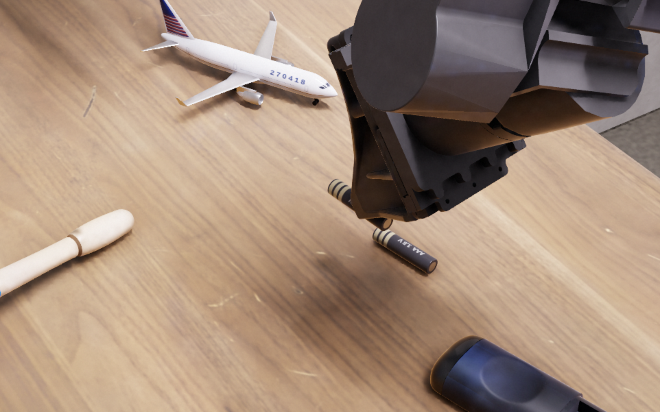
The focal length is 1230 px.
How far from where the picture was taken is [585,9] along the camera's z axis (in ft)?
1.676

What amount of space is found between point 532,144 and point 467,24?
36.4 cm

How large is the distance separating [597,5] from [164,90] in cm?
42.3

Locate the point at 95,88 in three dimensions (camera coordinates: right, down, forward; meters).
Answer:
(-0.167, -0.083, 0.871)

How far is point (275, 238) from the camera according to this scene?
75.0 centimetres

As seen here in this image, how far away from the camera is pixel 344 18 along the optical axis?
3.100ft

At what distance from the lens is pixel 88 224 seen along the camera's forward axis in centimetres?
72.9

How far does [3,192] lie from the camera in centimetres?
78.2

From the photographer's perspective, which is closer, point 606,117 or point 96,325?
point 606,117

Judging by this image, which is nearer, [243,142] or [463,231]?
[463,231]

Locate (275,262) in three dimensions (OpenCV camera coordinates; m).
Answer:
(-0.033, 0.034, 0.734)

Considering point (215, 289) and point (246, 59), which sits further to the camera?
point (246, 59)

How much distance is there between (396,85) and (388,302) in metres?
0.249

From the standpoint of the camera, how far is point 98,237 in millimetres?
726

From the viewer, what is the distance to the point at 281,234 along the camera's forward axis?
75.3 cm

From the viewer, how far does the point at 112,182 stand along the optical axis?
79.0cm

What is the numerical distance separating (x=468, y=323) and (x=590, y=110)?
8.49 inches
